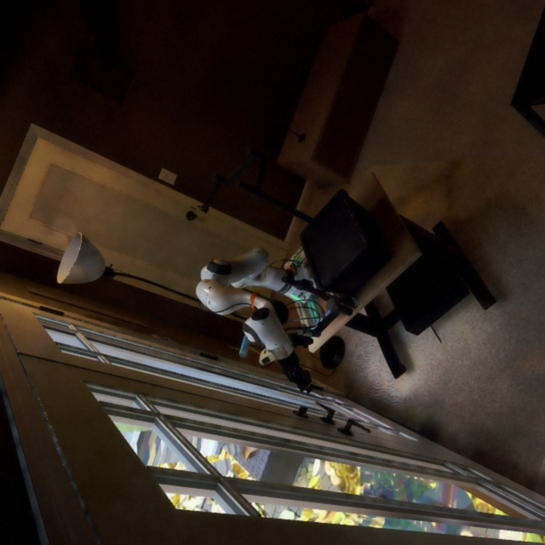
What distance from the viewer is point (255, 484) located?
3.302ft

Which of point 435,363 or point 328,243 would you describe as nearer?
point 328,243

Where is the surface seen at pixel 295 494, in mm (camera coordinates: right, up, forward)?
(46, -456, 1058)

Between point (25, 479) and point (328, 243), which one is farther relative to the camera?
point (328, 243)

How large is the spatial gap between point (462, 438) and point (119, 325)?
1802mm

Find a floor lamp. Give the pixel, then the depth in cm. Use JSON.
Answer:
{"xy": [80, 270], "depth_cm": 234.5}

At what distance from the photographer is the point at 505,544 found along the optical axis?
120.5 cm

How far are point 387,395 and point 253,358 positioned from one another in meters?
0.989

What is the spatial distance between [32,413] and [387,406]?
2350 mm

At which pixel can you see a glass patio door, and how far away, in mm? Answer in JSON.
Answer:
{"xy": [148, 364], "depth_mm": 1919}

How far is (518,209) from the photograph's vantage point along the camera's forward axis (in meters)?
2.692

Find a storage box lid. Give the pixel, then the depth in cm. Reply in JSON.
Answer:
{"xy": [331, 244], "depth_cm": 236.0}

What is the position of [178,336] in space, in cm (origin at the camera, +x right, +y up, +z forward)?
(-57.8, -39.5, 315.9)

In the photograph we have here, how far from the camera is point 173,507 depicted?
0.760 metres

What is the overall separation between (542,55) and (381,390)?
6.263 feet

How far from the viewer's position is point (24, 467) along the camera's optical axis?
704mm

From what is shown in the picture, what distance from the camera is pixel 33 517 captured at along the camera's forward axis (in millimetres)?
603

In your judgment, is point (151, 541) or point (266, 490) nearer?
point (151, 541)

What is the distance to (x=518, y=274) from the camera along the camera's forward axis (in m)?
2.569

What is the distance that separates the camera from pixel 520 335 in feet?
8.046
